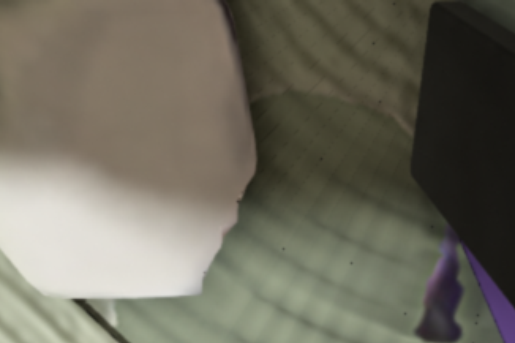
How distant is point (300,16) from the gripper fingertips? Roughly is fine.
2 in.

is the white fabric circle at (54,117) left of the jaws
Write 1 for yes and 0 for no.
1

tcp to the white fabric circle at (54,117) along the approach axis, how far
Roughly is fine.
1 in.

